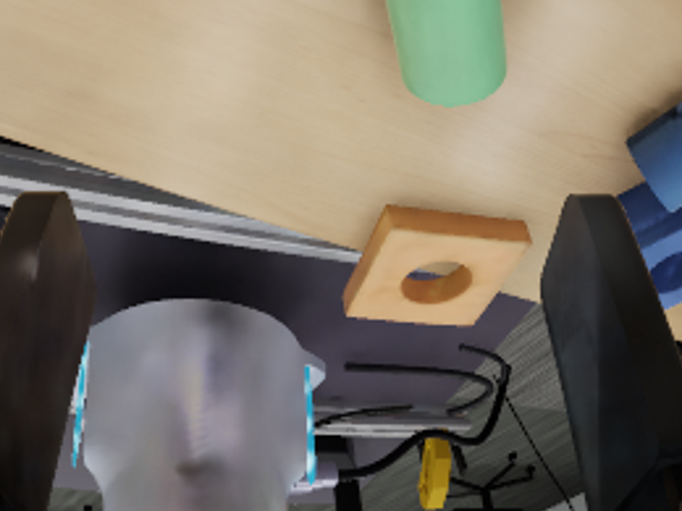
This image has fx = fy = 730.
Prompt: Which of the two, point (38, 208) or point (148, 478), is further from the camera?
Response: Point (148, 478)

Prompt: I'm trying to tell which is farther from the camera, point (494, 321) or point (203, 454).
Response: Point (494, 321)

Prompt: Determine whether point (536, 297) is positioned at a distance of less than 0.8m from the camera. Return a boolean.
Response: True

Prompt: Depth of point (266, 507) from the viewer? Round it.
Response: 0.39m

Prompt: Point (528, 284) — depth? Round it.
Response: 0.41m

